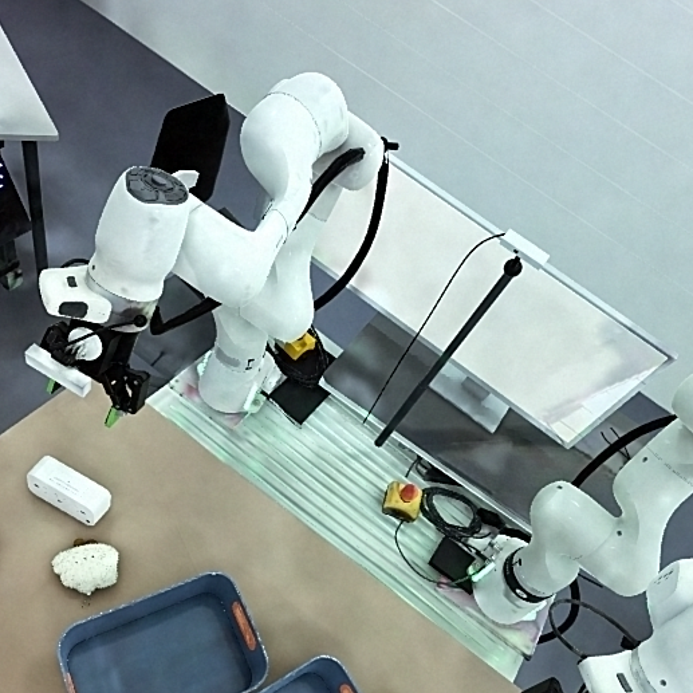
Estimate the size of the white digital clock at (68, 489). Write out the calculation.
Physical span: about 14.0 cm
Endpoints: (32, 469), (105, 511)
Span in pixels = sqrt((105 - 32)^2 + (511 - 469)^2) = 84 px
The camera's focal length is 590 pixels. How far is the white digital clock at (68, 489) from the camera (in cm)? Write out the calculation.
Depth = focal length * physical span / span in pixels = 590 * 14.0 / 84 = 98.3 cm
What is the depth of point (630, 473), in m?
1.061
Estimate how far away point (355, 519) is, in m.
1.410
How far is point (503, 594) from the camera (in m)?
1.302
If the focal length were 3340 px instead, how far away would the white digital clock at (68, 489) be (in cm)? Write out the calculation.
Depth = focal length * physical span / span in pixels = 3340 * 14.0 / 84 = 556.7 cm
